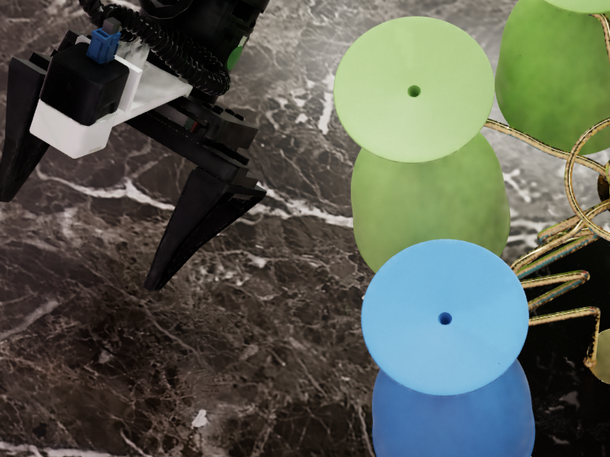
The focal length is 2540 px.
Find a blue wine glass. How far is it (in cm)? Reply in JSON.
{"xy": [450, 342], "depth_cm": 113.8}
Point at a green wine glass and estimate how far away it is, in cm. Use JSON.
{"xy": [382, 100], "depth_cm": 118.5}
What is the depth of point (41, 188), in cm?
150.7
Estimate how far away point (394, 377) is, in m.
1.130
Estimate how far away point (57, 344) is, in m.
1.470
